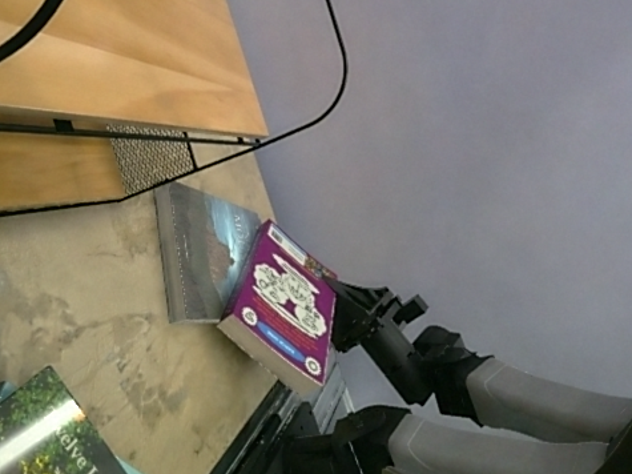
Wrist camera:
Comparing the wooden shelf at (x=37, y=67) with the dark blue grey book at (x=186, y=220), the object at greater depth is the dark blue grey book.
The distance between the lens and the purple book at (x=254, y=316) is 55.1 cm.
The camera is separated from the spot at pixel (x=434, y=235) by 83.8 cm.
In the real scene, the dark blue grey book at (x=186, y=220) and the purple book at (x=254, y=316) are separated by 12.7 cm, point to point.
Of the spot at pixel (x=524, y=453) and the spot at pixel (x=462, y=412), the camera is farther from the spot at pixel (x=462, y=412).
Measured from the camera, the spot at pixel (x=20, y=469) is 26.8 cm away.
